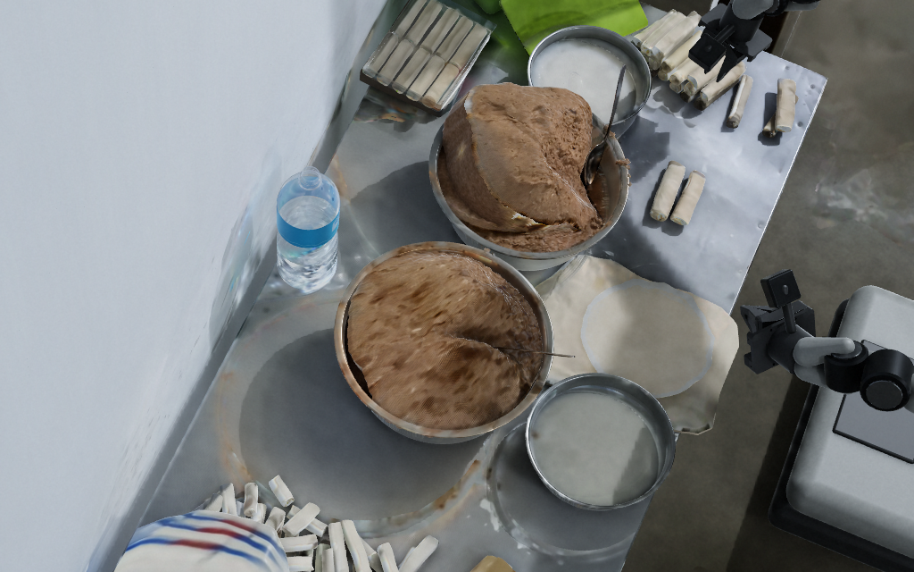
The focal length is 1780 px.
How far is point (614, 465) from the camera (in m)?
2.515
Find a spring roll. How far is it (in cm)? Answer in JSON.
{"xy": [684, 219], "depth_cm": 274.2}
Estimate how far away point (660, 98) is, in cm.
288.1
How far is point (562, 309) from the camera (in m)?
2.659
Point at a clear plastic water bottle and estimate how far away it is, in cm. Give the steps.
Pixel: (308, 210)
Endpoints: (277, 228), (338, 228)
Size in pixels = 338 - 277 = 61 px
Real size ≈ 8.6 cm
Distance from the camera = focal length · real size / size in pixels = 1780 · 8.6 / 61 = 251.0 cm
